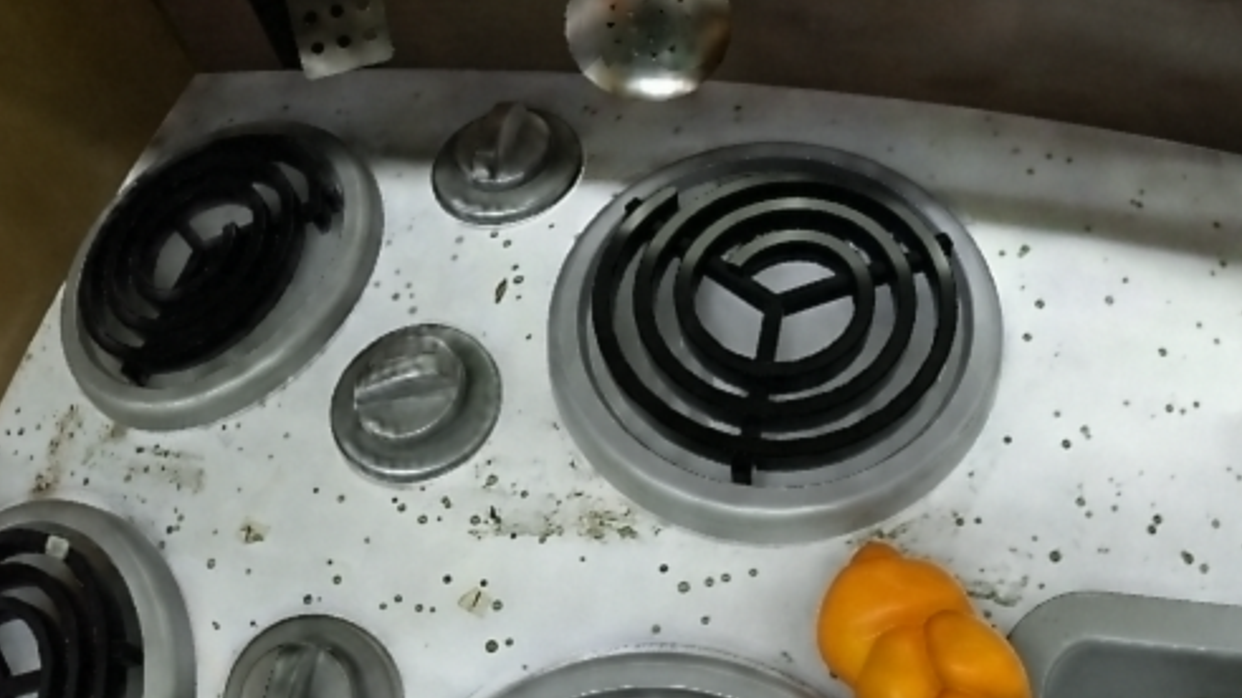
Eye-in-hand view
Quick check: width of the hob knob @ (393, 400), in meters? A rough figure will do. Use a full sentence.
Width-wise, the hob knob @ (393, 400) comes in at 0.03 meters.

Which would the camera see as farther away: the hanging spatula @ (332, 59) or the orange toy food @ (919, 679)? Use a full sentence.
When the hanging spatula @ (332, 59) and the orange toy food @ (919, 679) are compared by camera distance, the farther is the hanging spatula.

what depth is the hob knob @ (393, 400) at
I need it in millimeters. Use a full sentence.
The hob knob @ (393, 400) has a depth from the camera of 256 millimeters.

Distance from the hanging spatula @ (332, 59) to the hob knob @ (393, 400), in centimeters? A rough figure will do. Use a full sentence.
The distance of the hob knob @ (393, 400) from the hanging spatula @ (332, 59) is about 10 centimeters.

